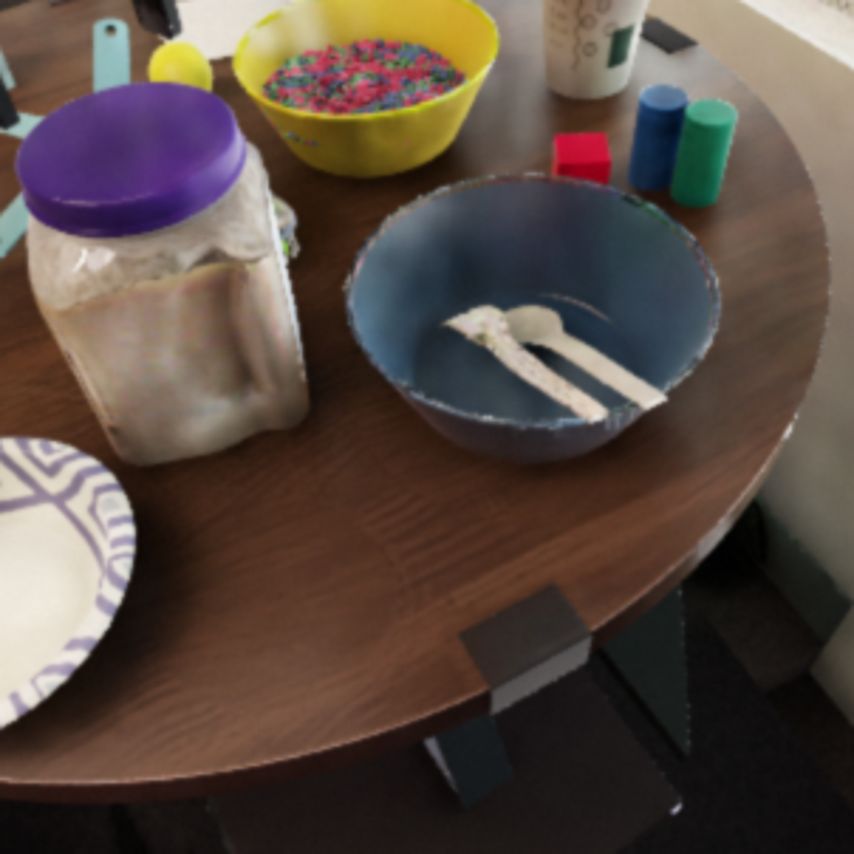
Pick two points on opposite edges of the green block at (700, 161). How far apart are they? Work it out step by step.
Real size ≈ 6.3 cm
Opposite edges: (691, 206), (714, 99)
Apparent size = √((714 - 691)² + (206 - 99)²) = 109 px
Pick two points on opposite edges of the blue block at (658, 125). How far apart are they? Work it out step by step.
Real size ≈ 6.2 cm
Opposite edges: (646, 188), (667, 84)
Apparent size = √((667 - 646)² + (188 - 84)²) = 106 px
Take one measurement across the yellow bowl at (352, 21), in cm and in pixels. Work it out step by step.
Real size ≈ 15.9 cm
Opposite edges: (238, 80), (482, 80)
Apparent size = 482 - 238 = 244 px
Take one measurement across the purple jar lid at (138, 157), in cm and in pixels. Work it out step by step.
Real size ≈ 8.7 cm
Opposite edges: (23, 186), (239, 132)
Apparent size = √((239 - 23)² + (186 - 132)²) = 223 px
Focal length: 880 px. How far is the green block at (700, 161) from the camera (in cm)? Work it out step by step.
Distance from the camera = focal length × real size / apparent size = 880 × 6.3 / 109 = 50.9 cm
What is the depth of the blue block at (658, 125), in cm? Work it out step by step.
Distance from the camera = focal length × real size / apparent size = 880 × 6.2 / 106 = 51.5 cm
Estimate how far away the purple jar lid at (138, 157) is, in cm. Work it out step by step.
Distance from the camera = focal length × real size / apparent size = 880 × 8.7 / 223 = 34.3 cm
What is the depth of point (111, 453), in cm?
45.2
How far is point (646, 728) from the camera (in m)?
1.400
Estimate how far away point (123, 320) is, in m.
0.369
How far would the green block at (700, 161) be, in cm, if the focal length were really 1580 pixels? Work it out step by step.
Distance from the camera = focal length × real size / apparent size = 1580 × 6.3 / 109 = 91.3 cm
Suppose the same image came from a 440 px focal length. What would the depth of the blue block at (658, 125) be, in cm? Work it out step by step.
Distance from the camera = focal length × real size / apparent size = 440 × 6.2 / 106 = 25.7 cm
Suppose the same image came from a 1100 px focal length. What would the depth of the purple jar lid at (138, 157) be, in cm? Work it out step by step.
Distance from the camera = focal length × real size / apparent size = 1100 × 8.7 / 223 = 42.9 cm
